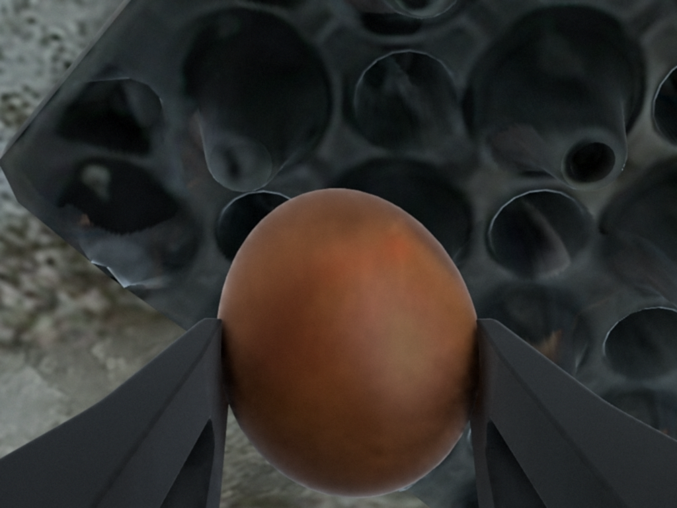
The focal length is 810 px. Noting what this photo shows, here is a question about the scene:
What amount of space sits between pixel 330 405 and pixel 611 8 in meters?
0.102

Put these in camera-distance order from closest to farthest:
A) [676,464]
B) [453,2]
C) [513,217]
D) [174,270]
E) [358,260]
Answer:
[676,464] < [358,260] < [453,2] < [174,270] < [513,217]

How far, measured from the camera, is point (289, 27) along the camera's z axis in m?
0.158

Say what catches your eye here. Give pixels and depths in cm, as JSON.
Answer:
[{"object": "egg", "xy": [396, 322], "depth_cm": 10.0}]

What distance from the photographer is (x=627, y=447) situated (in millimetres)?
70

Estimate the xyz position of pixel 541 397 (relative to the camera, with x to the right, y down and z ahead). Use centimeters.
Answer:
(2.1, 1.5, 8.2)

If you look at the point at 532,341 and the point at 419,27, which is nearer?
the point at 419,27

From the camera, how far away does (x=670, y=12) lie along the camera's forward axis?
0.507 feet

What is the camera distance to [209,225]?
0.595ft

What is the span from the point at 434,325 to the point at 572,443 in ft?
0.107

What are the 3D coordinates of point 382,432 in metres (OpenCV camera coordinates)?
(0.005, 0.022, 0.098)

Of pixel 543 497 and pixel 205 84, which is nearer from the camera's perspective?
pixel 543 497

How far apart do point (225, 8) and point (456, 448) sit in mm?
128

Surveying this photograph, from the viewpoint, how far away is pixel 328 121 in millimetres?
167

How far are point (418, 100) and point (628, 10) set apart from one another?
0.052 m

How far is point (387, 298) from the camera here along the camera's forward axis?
3.97 inches

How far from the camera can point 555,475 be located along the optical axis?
0.076m

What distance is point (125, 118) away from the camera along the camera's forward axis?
0.179 meters
